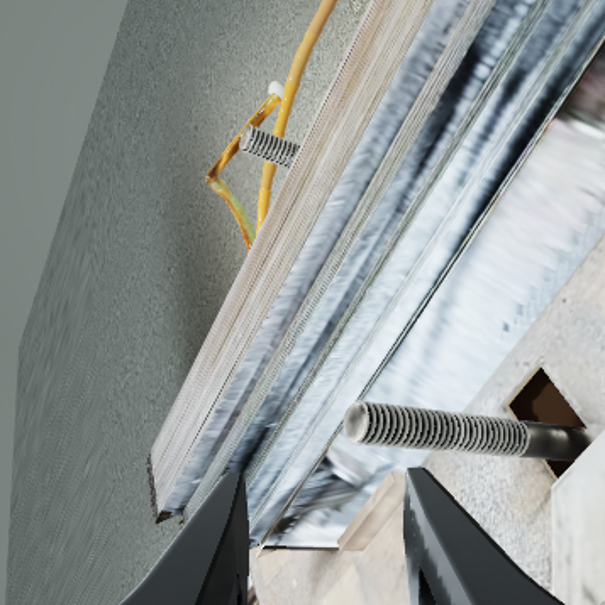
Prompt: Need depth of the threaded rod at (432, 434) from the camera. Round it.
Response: about 0.19 metres

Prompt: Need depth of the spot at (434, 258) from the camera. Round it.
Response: about 0.22 metres

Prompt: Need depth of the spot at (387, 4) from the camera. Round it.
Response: about 0.21 metres

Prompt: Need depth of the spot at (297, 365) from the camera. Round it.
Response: about 0.25 metres

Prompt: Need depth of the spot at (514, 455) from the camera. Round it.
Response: about 0.21 metres

